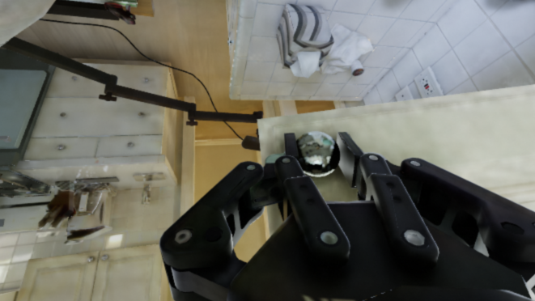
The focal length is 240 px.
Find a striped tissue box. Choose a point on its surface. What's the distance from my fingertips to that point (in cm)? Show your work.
Where the fingertips would meet: pixel (314, 144), depth: about 17.3 cm
Striped tissue box: pixel (314, 37), depth: about 60.6 cm
Ahead = object depth - fingertip depth = 60.6 - 17.3 = 43.3 cm
Right of the fingertips: about 7.5 cm
Down from the fingertips: about -22.6 cm
Straight-line distance = sqrt(ahead^2 + right^2 + down^2) = sqrt(43.3^2 + 7.5^2 + (-22.6)^2) = 49.4 cm
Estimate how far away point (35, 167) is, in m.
1.42
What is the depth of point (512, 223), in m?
0.08
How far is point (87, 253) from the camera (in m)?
1.52
